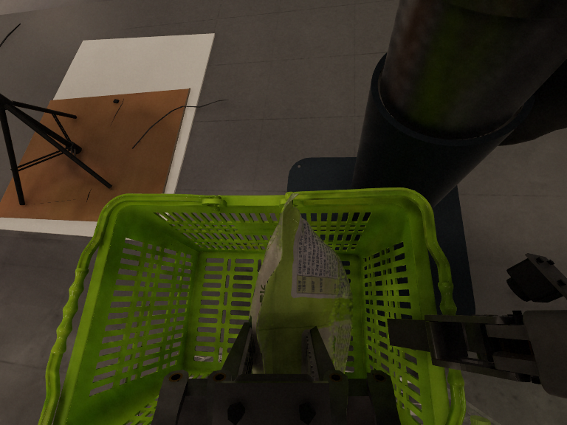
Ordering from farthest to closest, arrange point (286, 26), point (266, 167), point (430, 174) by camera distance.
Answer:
point (286, 26) → point (266, 167) → point (430, 174)

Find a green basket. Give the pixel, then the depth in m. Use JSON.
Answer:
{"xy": [413, 215], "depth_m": 0.258}

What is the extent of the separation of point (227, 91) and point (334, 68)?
0.580 meters

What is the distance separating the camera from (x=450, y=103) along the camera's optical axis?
215 millimetres

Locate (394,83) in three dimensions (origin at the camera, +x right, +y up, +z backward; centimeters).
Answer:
(10.4, 12.1, -24.4)

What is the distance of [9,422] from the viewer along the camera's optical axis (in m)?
1.000

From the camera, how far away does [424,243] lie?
9.78 inches

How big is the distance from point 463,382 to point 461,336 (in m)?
0.046

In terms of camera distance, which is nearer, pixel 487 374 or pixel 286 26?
pixel 487 374

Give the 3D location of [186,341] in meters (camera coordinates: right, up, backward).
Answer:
(-0.155, -0.207, -0.416)

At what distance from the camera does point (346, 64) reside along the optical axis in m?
1.355

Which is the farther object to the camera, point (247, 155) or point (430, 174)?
point (247, 155)

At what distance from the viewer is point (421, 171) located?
29.6 centimetres

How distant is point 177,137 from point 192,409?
55.21 inches

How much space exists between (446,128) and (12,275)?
70.08 inches

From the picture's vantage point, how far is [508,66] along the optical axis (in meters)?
0.176

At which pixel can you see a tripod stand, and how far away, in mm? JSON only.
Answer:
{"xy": [70, 147], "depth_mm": 1355}

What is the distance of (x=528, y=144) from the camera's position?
3.469 feet

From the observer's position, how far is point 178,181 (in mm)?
1267
